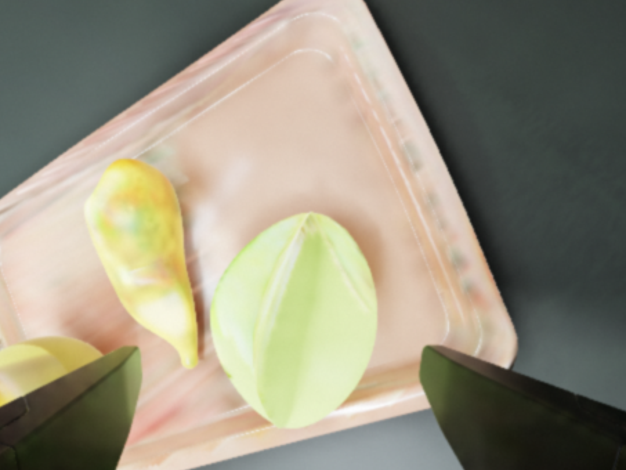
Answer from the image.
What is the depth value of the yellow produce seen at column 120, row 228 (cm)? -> 13.7 centimetres
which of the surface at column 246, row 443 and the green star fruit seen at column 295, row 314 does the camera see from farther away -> The surface at column 246, row 443
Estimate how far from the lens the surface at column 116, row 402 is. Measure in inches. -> 3.1 inches
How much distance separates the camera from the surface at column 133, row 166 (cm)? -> 13.9 centimetres
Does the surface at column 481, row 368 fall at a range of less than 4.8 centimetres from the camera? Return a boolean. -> False
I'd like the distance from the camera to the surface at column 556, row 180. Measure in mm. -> 146 millimetres
